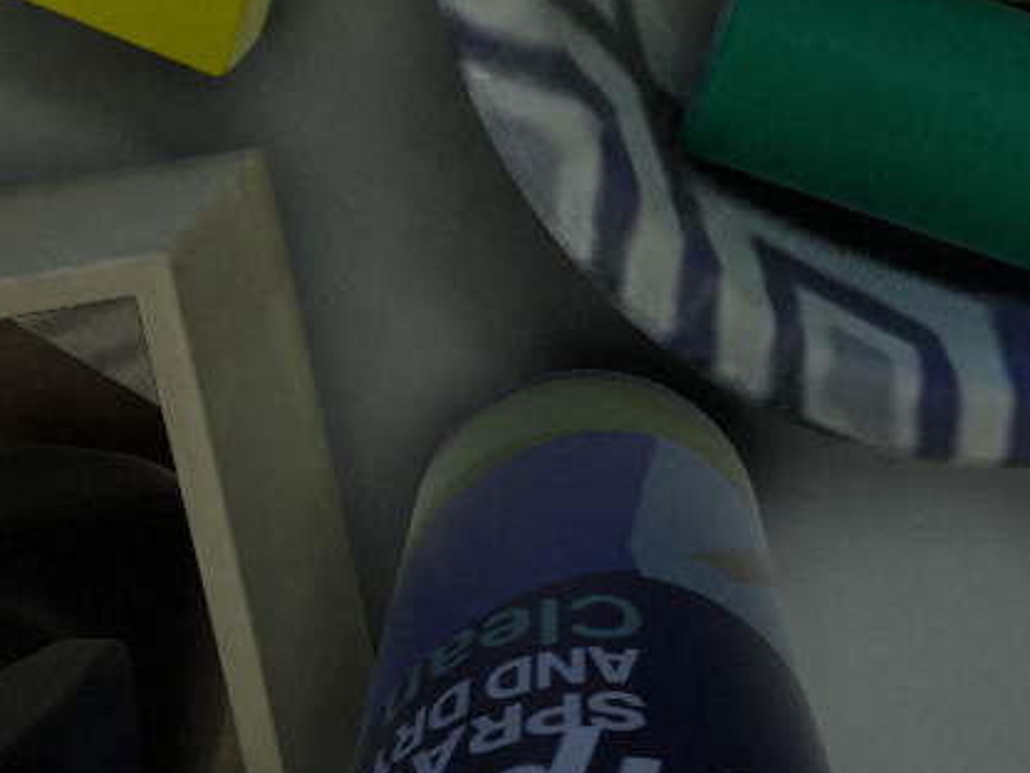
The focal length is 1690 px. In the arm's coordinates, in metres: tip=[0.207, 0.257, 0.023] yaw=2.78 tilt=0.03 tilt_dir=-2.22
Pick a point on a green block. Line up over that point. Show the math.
Green block: at (954, 167)
Where the gripper would land: (655, 295)
Gap right in the image ≈ 0.036 m
Gap up in the image ≈ 0.015 m
Image right, in the arm's axes = (cos(yaw), sin(yaw)) = (cos(2.78), sin(2.78)) = (-0.935, 0.354)
Image up, in the arm's axes = (-sin(yaw), cos(yaw)) = (-0.354, -0.935)
Move = gap right × image right + gap up × image up = 0.036 × (-0.935, 0.354) + 0.015 × (-0.354, -0.935) = (-0.039, -0.001) m
Target = tip + move = (0.207, 0.257) + (-0.039, -0.001) = (0.168, 0.256) m
Distance to move = √((-0.039)² + (-0.001)²) = 0.039 m
Already lined up (within 0.02 m)? 0.039 ≥ 0.02, so no
